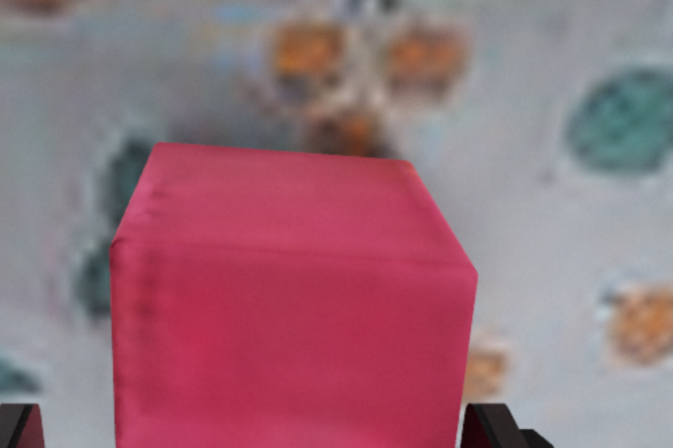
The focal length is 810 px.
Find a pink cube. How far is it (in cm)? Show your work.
Location: (272, 346)
Endpoints: (112, 335), (468, 351)
Size in pixels = √((468 - 112)² + (351 - 335)²) = 356 px
True size ≈ 6.9 cm
Depth = focal length × true size / size in pixels = 810 × 6.9 / 356 = 15.7 cm
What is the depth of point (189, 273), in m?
0.150
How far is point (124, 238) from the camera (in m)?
0.150
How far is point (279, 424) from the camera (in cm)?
16.4
